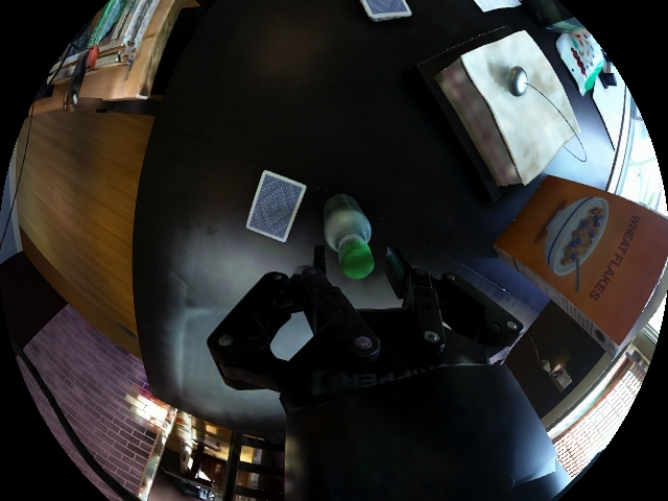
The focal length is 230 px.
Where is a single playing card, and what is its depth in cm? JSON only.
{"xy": [279, 209], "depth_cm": 31.2}
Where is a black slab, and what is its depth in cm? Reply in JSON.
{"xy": [462, 144], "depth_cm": 25.0}
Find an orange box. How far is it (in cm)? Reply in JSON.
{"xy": [576, 247], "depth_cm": 19.4}
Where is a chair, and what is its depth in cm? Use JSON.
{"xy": [230, 473], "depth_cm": 59.1}
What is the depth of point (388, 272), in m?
0.164
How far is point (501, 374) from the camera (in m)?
0.039
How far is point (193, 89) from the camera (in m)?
0.231
